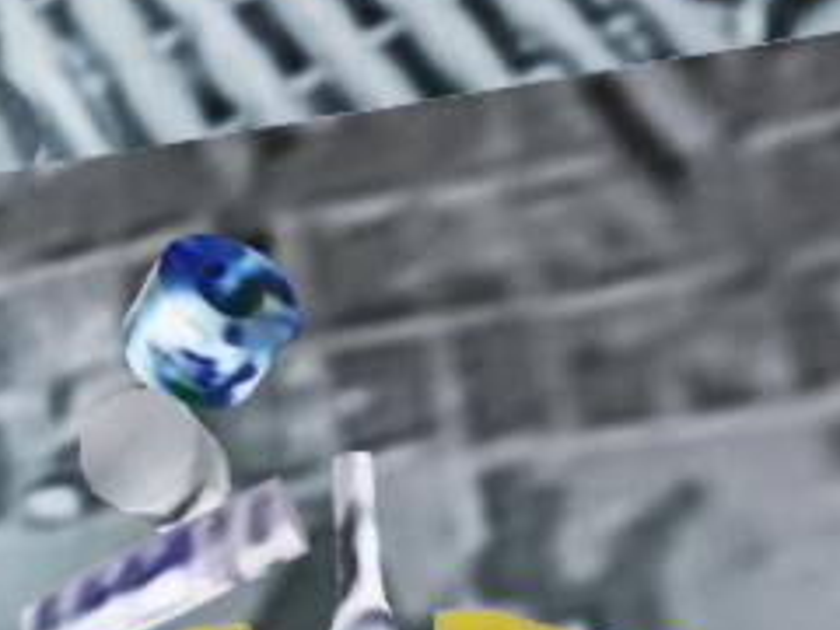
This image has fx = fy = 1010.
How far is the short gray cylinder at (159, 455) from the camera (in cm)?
11.2
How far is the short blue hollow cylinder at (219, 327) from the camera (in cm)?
11.7
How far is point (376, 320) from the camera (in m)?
0.132
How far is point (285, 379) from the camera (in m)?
0.130
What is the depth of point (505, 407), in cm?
12.5
